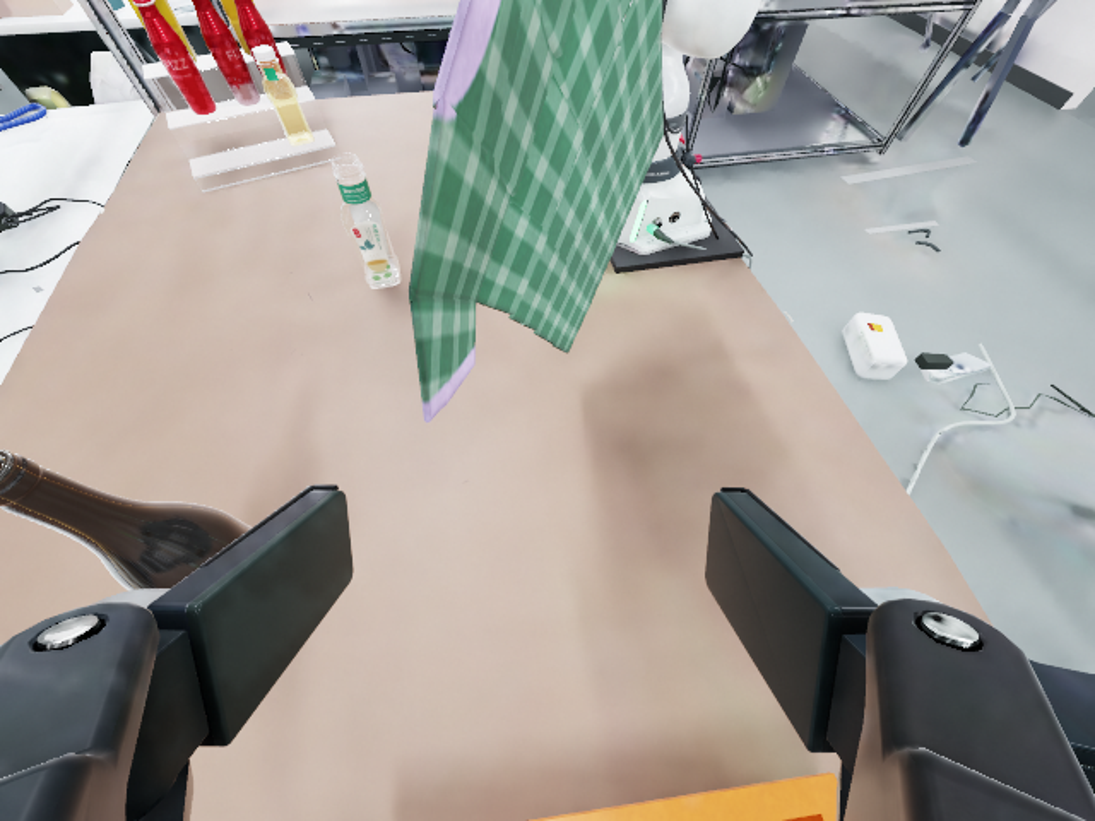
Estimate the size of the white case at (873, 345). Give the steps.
Physical size ≈ 25.8 cm
Edge pixels: (863, 313), (885, 379)
Size in the image = √((885 - 863)² + (379 - 313)²) = 70 px
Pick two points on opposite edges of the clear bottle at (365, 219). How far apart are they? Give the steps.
Physical size ≈ 6.0 cm
Edge pixels: (344, 227), (382, 214)
Size in the image = √((382 - 344)² + (227 - 214)²) = 40 px
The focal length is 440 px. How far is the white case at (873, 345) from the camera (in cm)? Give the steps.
Depth = focal length × physical size / size in the image = 440 × 25.8 / 70 = 162.2 cm
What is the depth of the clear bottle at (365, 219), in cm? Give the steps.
Depth = focal length × physical size / size in the image = 440 × 6.0 / 40 = 66.0 cm
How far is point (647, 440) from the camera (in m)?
0.598
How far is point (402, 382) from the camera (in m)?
0.645
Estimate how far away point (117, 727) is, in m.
0.035
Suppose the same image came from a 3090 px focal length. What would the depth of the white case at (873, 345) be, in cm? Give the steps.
Depth = focal length × physical size / size in the image = 3090 × 25.8 / 70 = 1138.9 cm
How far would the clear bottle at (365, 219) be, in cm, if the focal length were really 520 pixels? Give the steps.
Depth = focal length × physical size / size in the image = 520 × 6.0 / 40 = 78.0 cm
